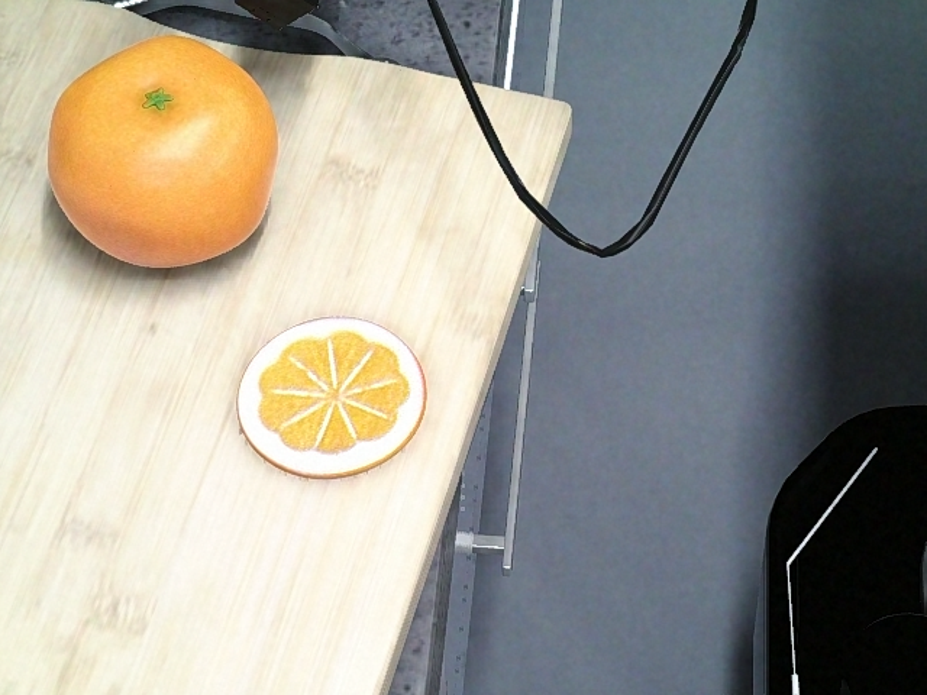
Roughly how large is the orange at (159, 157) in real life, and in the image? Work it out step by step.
Real size ≈ 7.1 cm
Edges: (60, 207), (269, 103)
Size in the image = √((269 − 60)² + (207 − 103)²) = 233 px
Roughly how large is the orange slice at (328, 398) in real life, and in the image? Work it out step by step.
Real size ≈ 5.8 cm
Edges: (237, 398), (427, 398)
Size in the image = 427 − 237 = 190 px
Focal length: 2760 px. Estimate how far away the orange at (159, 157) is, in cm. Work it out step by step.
Depth = focal length × real size / size in the image = 2760 × 7.1 / 233 = 84.1 cm
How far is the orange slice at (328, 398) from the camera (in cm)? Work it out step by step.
Depth = focal length × real size / size in the image = 2760 × 5.8 / 190 = 84.3 cm
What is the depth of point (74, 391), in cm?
84.9
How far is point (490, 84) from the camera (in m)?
0.93
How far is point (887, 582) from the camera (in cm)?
152.3
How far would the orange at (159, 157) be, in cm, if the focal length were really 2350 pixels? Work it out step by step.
Depth = focal length × real size / size in the image = 2350 × 7.1 / 233 = 71.6 cm
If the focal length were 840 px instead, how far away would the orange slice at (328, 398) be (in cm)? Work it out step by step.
Depth = focal length × real size / size in the image = 840 × 5.8 / 190 = 25.6 cm
